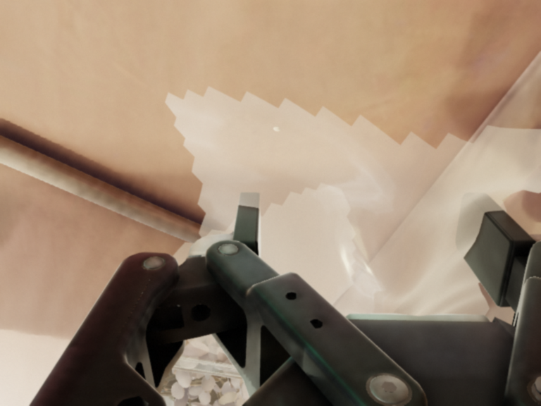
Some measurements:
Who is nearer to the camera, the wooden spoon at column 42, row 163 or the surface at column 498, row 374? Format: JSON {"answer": "surface at column 498, row 374"}
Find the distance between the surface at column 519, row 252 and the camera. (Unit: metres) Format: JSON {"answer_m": 0.128}
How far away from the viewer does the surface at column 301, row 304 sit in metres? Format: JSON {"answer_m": 0.091}
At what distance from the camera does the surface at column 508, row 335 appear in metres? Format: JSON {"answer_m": 0.093}
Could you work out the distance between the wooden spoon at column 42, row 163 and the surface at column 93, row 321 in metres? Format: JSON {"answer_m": 0.157}
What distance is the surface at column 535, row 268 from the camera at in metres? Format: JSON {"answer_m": 0.111}
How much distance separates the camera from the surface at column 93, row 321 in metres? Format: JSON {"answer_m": 0.094}
